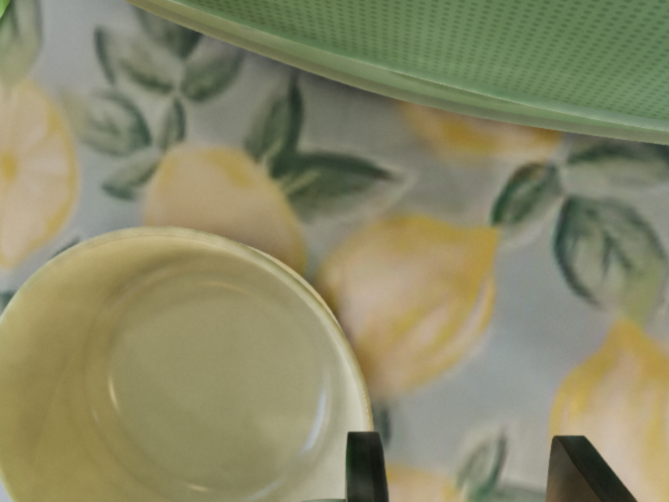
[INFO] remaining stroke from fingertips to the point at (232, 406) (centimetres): 16.2
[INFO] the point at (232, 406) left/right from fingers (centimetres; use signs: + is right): -7.1
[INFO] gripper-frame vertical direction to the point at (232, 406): down
